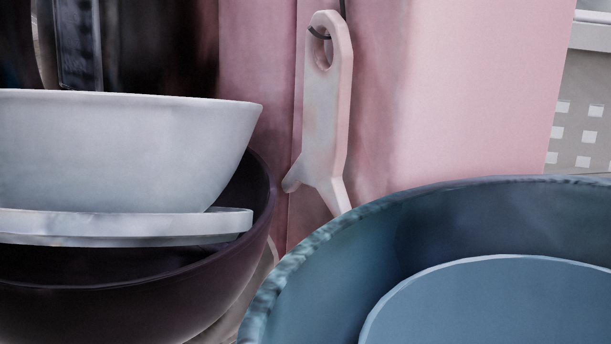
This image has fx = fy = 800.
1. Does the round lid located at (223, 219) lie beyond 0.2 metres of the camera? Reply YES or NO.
YES
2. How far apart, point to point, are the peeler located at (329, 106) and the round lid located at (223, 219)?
0.067 metres
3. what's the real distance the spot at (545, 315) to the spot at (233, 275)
0.134 metres
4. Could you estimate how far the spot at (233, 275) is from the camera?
0.355 metres
